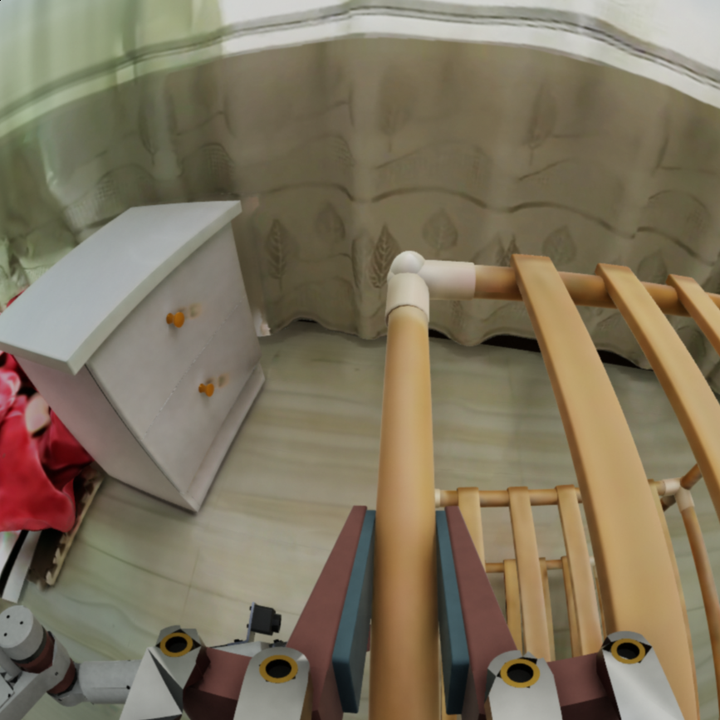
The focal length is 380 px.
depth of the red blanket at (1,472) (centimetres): 53
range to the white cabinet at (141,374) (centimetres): 49
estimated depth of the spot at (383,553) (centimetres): 9
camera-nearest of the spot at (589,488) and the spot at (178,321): spot at (589,488)
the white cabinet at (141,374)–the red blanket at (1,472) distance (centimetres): 48
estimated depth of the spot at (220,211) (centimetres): 60
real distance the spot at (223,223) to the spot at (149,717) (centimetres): 67
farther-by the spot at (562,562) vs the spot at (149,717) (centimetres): 47
